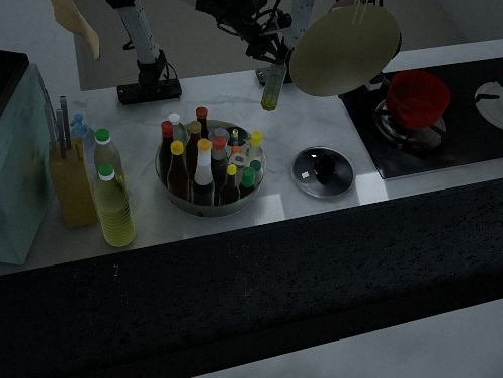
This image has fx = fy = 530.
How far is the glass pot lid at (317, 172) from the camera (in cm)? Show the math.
Physical span ≈ 19.1 cm
Opposite edges: (291, 172), (354, 172)
Span in the image = 354 - 291 = 63 px
Depth = focal length × physical span / span in the image = 530 × 19.1 / 63 = 160.7 cm
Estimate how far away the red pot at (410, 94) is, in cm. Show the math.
Physical span ≈ 19.9 cm
Opposite edges: (385, 104), (450, 92)
Span in the image = √((450 - 385)² + (104 - 92)²) = 66 px
Depth = focal length × physical span / span in the image = 530 × 19.9 / 66 = 159.8 cm
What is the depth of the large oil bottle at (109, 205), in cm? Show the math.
Physical span ≈ 7.1 cm
Opposite edges: (98, 208), (128, 201)
Span in the image = √((128 - 98)² + (208 - 201)²) = 31 px
Depth = focal length × physical span / span in the image = 530 × 7.1 / 31 = 121.4 cm
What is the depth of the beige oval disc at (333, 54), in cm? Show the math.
Physical span ≈ 22.2 cm
Opposite edges: (290, 76), (397, 23)
Span in the image = √((397 - 290)² + (76 - 23)²) = 119 px
Depth = focal length × physical span / span in the image = 530 × 22.2 / 119 = 98.9 cm
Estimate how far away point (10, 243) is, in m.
1.222
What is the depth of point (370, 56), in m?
1.048
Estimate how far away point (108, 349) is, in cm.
188.6
